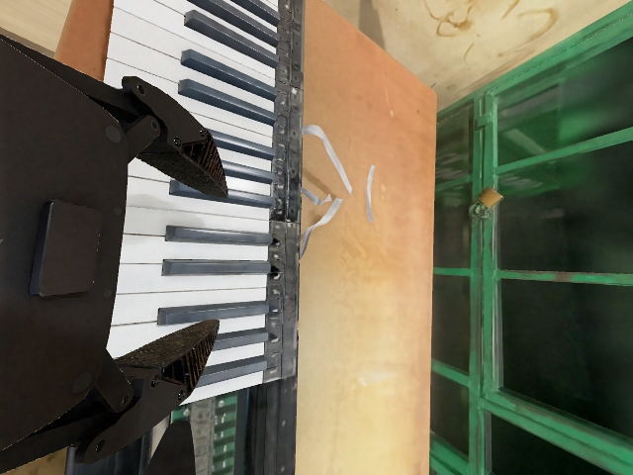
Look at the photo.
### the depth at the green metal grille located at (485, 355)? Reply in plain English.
Estimated at 45.7 centimetres.

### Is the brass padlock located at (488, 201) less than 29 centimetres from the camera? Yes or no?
No

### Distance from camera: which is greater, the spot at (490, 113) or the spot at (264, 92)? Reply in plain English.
Probably the spot at (490, 113).

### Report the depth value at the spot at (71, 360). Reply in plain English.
Depth: 5.5 centimetres.

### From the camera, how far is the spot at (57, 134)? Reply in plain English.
About 5.2 centimetres from the camera.

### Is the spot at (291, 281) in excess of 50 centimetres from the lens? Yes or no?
No

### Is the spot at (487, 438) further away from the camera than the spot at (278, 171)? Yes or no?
Yes

